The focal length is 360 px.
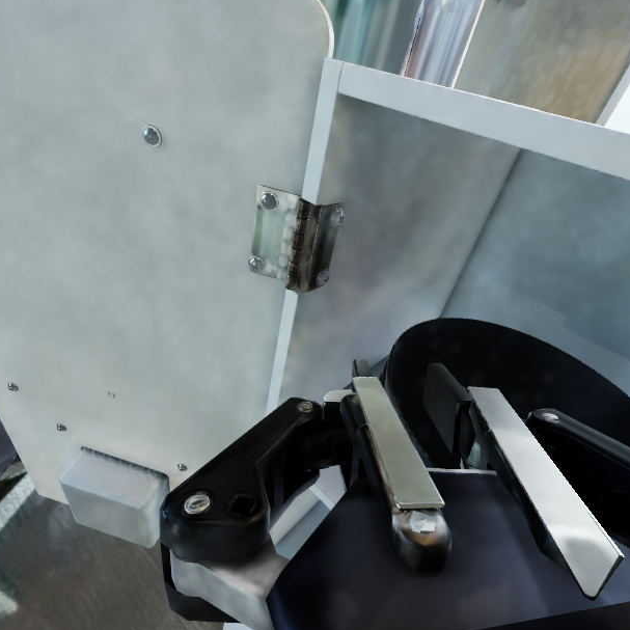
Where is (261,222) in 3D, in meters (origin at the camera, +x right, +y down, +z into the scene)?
(-0.026, -0.044, 0.172)

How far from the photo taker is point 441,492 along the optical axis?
3.33 inches

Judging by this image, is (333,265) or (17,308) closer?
(333,265)

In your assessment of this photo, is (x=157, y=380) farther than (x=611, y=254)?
No

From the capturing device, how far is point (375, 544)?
70 mm

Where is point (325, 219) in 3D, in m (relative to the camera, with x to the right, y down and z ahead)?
(0.005, -0.043, 0.162)

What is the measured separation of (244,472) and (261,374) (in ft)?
0.474

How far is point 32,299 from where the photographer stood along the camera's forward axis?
0.240 m

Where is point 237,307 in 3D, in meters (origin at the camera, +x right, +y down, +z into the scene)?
(-0.044, -0.004, 0.204)

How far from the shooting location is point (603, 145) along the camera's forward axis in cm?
8.7

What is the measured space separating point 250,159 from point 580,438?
0.158 meters

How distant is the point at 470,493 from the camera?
8.5 cm

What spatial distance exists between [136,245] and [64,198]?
42 millimetres

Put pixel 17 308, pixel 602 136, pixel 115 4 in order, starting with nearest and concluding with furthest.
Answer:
1. pixel 602 136
2. pixel 115 4
3. pixel 17 308

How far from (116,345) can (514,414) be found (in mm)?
239

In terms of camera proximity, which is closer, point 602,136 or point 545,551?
point 545,551

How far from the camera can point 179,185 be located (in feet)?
0.567

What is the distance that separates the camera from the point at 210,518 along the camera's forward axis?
73 mm

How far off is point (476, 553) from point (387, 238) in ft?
0.587

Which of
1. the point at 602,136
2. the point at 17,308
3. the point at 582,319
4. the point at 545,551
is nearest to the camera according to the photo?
the point at 545,551

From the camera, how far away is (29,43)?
6.06 inches

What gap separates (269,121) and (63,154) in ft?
0.352

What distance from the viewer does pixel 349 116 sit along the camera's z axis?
141mm
